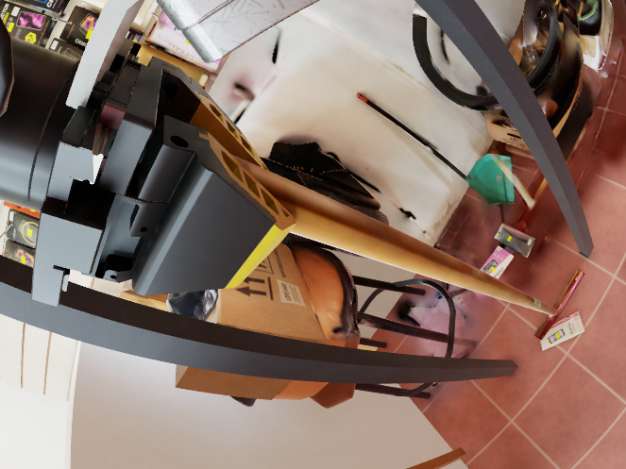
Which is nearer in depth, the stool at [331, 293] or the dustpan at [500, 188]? It's the stool.
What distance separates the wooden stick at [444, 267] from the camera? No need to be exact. Around 25 cm.
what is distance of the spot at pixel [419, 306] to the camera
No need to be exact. I'd estimate 144 cm.
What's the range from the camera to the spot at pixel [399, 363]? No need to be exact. It's roughly 56 cm from the lens.
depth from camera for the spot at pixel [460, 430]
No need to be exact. Its depth is about 107 cm.
